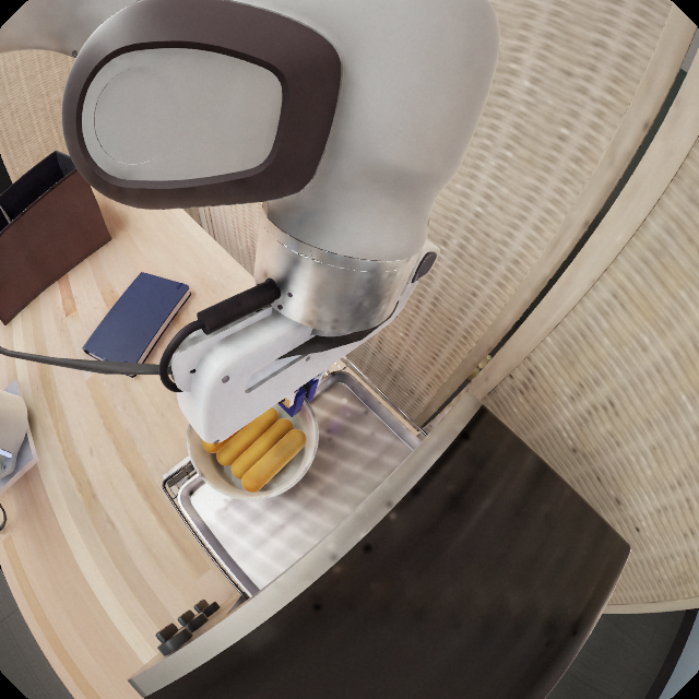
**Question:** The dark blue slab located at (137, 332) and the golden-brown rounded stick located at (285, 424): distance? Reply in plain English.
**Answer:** The distance separating the dark blue slab located at (137, 332) and the golden-brown rounded stick located at (285, 424) is roughly 0.408 m.

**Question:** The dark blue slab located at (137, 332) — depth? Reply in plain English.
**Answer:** The range from the camera to the dark blue slab located at (137, 332) is 0.509 m.

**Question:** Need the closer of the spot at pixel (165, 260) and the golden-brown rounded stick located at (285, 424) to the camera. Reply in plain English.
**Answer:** Between the spot at pixel (165, 260) and the golden-brown rounded stick located at (285, 424), the one more in the foreground is the golden-brown rounded stick located at (285, 424).

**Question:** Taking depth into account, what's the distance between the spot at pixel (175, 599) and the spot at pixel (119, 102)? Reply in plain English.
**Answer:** The vector from the spot at pixel (175, 599) to the spot at pixel (119, 102) has a length of 0.512 m.

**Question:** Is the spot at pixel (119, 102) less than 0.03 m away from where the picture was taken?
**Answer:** no

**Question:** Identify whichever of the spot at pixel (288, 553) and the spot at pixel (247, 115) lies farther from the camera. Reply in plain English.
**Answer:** As for the spot at pixel (288, 553) and the spot at pixel (247, 115), the farther away is the spot at pixel (288, 553).

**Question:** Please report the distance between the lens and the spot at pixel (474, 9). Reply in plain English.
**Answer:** Relative to the camera, the spot at pixel (474, 9) sits at a depth of 0.061 m.

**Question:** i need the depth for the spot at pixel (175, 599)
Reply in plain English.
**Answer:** The distance from the camera to the spot at pixel (175, 599) is 0.309 m.

